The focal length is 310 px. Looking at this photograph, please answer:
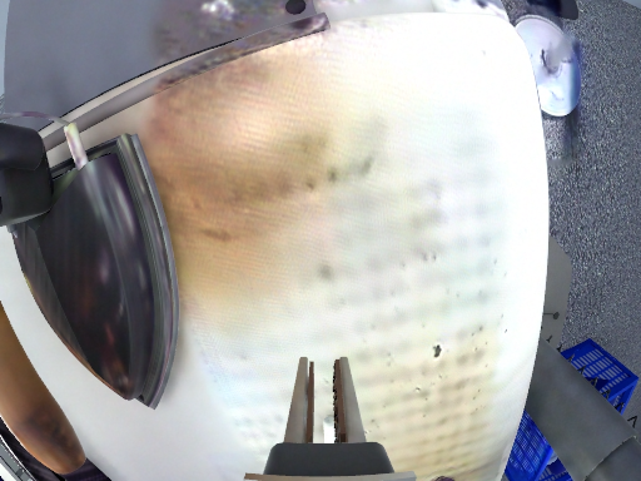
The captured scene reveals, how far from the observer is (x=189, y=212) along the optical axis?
0.203 metres

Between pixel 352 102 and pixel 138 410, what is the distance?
34.6 centimetres

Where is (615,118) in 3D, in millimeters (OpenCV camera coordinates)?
(1490, -617, 996)

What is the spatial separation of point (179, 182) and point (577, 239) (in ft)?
5.425

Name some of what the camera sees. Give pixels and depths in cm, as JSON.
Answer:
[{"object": "dark clothes iron", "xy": [54, 217], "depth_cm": 15.5}]

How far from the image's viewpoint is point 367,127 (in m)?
0.189

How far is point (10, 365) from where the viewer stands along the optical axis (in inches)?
3.86

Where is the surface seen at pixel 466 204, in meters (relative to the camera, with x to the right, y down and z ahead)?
(0.101, -0.025, 0.201)

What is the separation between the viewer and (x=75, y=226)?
0.161m

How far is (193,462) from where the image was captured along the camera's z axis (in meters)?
0.277

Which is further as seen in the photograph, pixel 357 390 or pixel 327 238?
pixel 357 390

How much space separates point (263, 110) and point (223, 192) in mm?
59

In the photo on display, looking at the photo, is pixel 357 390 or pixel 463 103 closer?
pixel 463 103

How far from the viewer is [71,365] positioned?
24.5 centimetres

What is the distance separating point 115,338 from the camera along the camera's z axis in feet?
0.608

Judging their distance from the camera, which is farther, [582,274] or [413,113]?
[582,274]

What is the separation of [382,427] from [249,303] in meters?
0.174

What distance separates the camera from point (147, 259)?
0.197 metres
